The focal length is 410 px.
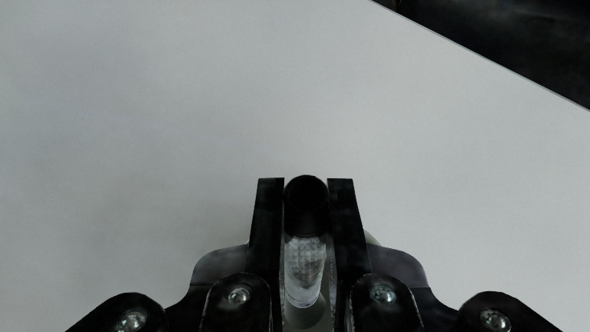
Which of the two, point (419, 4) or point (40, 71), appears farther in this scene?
point (419, 4)

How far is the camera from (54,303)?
0.305 m

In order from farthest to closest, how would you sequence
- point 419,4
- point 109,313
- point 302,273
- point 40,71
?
1. point 419,4
2. point 40,71
3. point 302,273
4. point 109,313

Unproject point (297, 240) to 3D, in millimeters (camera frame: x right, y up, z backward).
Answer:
(1, -21, -114)

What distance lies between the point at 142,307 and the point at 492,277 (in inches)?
11.31

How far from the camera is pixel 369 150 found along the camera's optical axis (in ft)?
1.029

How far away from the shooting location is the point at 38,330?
0.303m

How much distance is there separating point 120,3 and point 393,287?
0.339m

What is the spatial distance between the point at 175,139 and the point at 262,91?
0.251 ft

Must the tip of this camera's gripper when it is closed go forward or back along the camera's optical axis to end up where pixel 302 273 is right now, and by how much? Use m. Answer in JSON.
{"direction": "forward", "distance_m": 0.019}

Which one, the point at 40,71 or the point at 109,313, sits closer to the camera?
the point at 109,313

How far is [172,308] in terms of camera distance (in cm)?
8.1

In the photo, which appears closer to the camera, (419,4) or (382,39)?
(382,39)

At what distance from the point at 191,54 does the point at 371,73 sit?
0.142 m

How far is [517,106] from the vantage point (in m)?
0.315

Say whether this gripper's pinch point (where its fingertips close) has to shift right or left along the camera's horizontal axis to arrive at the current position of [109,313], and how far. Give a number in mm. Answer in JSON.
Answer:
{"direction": "left", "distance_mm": 35}

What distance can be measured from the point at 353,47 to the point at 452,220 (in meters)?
0.152

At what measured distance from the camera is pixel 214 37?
32.9 cm

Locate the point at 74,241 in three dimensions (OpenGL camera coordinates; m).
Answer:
(-0.165, -0.057, -0.311)

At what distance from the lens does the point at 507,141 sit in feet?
1.023

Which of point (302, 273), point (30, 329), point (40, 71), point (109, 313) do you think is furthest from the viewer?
point (40, 71)

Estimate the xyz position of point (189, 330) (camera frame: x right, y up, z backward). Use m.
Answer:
(-0.019, -0.030, -0.076)

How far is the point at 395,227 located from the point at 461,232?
48mm

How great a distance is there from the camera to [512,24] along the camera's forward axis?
0.612 meters

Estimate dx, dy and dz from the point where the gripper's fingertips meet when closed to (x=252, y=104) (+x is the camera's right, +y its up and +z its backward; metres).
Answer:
(-0.036, 0.059, -0.200)

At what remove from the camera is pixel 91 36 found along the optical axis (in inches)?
13.05

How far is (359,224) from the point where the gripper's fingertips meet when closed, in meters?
0.026
